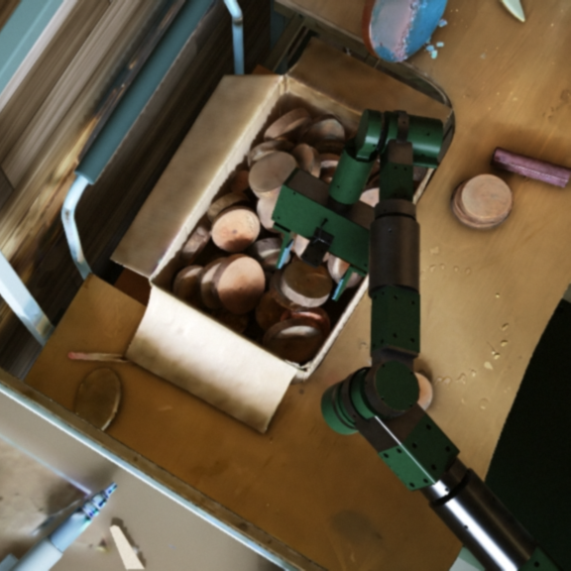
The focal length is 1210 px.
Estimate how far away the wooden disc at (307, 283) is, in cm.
170.8
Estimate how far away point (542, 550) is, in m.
1.398
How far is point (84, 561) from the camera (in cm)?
158.2
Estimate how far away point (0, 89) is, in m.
1.207
